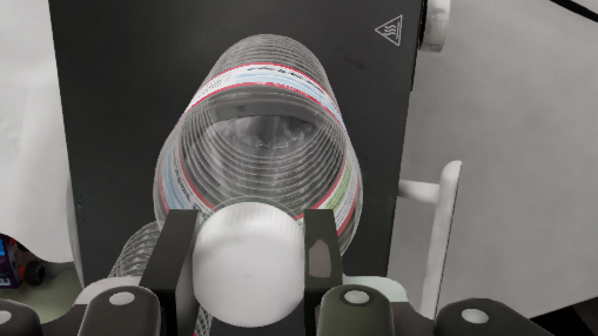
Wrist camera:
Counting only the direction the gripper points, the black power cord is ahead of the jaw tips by 14 inches.
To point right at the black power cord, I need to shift 9 inches to the right and 1 inch up.
